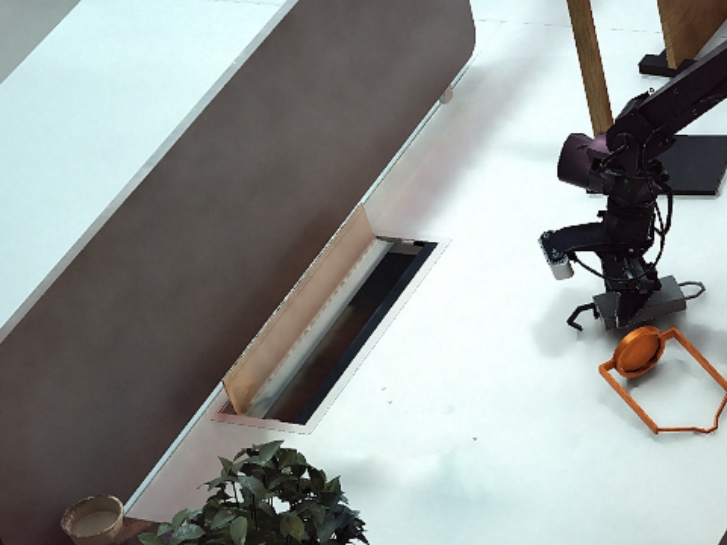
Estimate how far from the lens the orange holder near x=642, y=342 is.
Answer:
11.4 feet
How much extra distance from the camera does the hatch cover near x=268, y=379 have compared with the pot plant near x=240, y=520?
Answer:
2.2 feet
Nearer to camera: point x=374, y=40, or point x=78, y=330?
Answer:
Point x=78, y=330
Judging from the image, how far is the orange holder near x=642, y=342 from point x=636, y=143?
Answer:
0.8 feet
